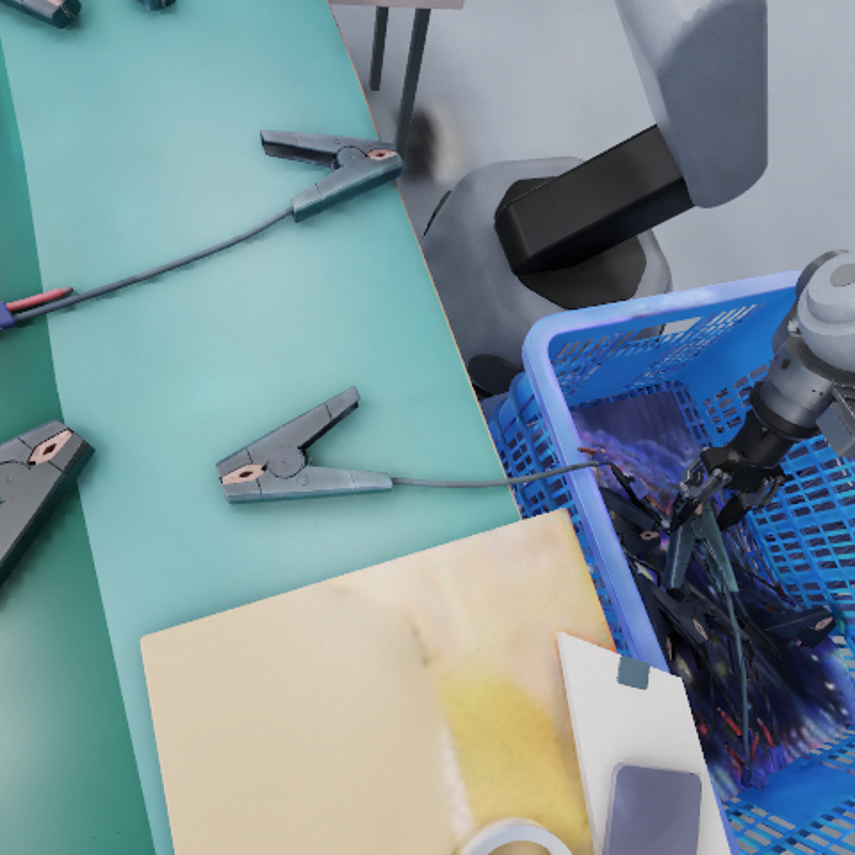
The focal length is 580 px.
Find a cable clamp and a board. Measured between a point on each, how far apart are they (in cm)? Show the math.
Cable clamp: at (335, 189), depth ≈ 51.3 cm
Board: at (266, 693), depth ≈ 37.1 cm
Offset in the image plane ≈ 38.2 cm
Depth offset = 51.3 - 37.1 = 14.2 cm
Total distance = sqrt(offset in the image plane^2 + depth offset^2) = sqrt(38.2^2 + 14.2^2) = 40.8 cm
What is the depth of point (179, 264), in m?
0.464
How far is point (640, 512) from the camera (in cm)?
83.4
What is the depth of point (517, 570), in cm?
44.6
